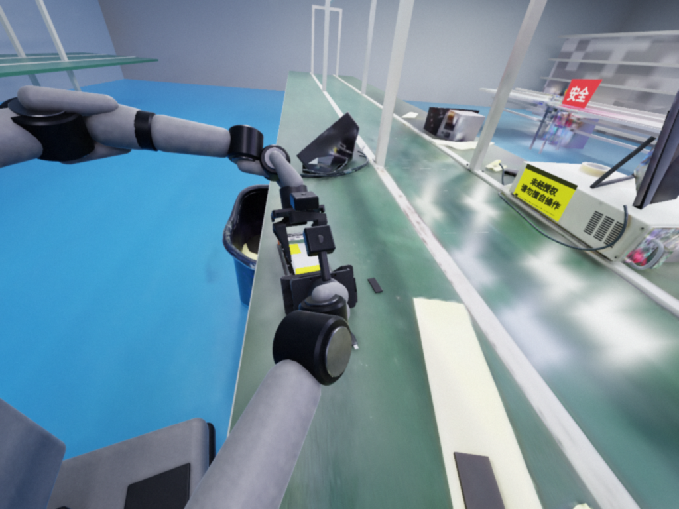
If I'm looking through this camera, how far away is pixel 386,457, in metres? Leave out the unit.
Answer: 0.310
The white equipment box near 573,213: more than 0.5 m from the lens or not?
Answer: yes
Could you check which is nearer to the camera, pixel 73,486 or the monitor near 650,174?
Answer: monitor near 650,174
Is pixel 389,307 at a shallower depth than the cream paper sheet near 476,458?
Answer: no
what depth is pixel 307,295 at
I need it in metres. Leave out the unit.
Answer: 0.421
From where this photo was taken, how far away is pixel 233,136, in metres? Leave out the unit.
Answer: 0.490
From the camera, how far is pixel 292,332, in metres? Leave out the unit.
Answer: 0.252
